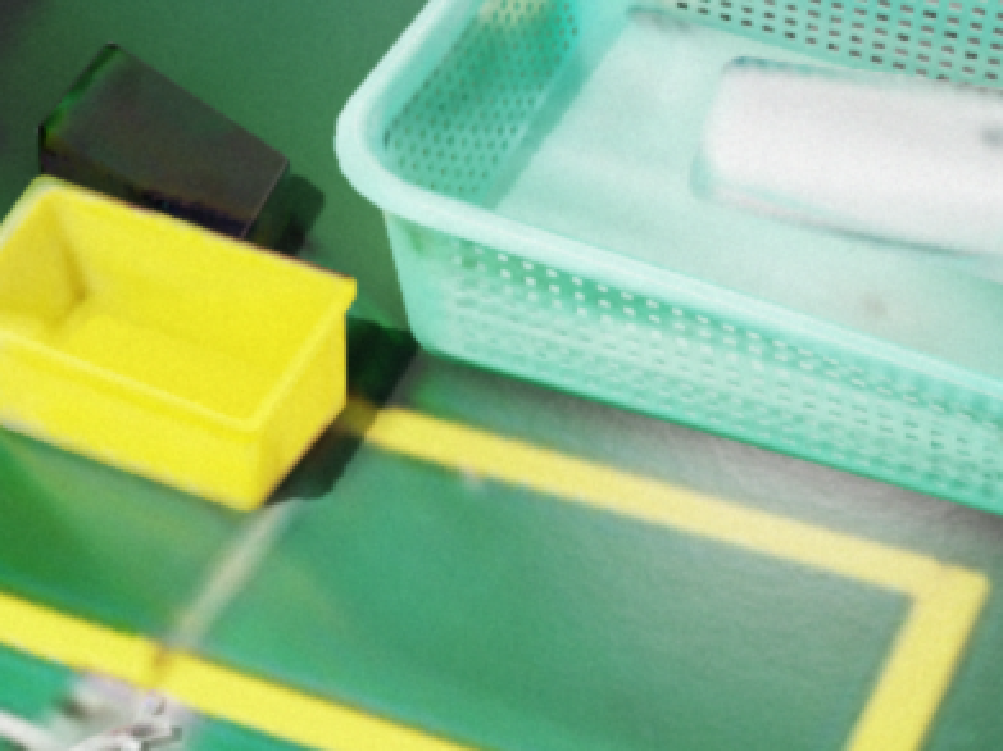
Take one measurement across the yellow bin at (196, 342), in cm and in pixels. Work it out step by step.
Physical size ~ 10.8 cm
Edges: (107, 463), (187, 223)
Apparent size = sqrt((187 - 107)**2 + (463 - 223)**2) = 253 px
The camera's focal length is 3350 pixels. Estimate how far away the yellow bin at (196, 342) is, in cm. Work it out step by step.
Distance from the camera = focal length * physical size / apparent size = 3350 * 10.8 / 253 = 143.0 cm
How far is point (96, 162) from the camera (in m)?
1.436
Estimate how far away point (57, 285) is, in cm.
139.3
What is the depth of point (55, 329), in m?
1.390
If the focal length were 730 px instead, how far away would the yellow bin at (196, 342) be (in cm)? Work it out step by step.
Distance from the camera = focal length * physical size / apparent size = 730 * 10.8 / 253 = 31.2 cm
